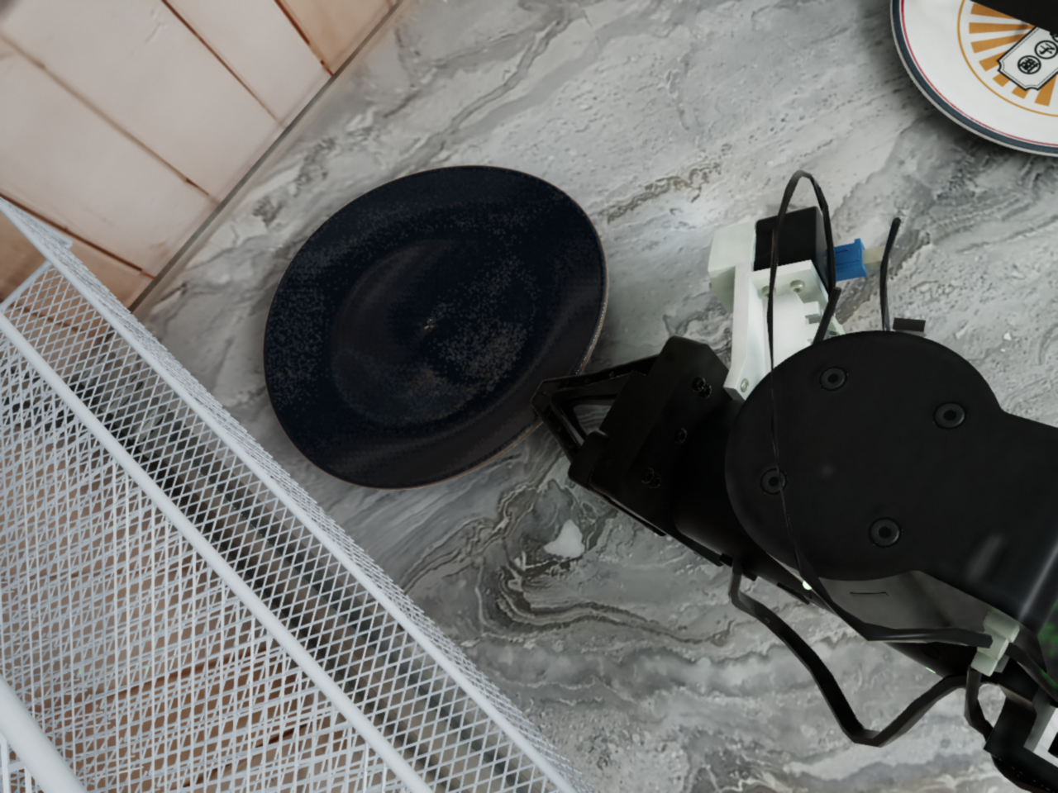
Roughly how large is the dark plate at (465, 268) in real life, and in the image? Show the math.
True size: about 20.1 cm
Edges: (280, 425), (590, 218)
Apparent size = sqrt((590 - 280)^2 + (425 - 218)^2) = 373 px
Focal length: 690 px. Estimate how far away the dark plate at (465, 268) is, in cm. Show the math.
Depth = focal length * true size / apparent size = 690 * 20.1 / 373 = 37.2 cm
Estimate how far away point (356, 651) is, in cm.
39.5
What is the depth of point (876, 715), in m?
0.328
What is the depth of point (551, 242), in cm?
36.1
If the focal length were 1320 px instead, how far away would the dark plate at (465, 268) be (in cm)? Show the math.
Depth = focal length * true size / apparent size = 1320 * 20.1 / 373 = 71.1 cm
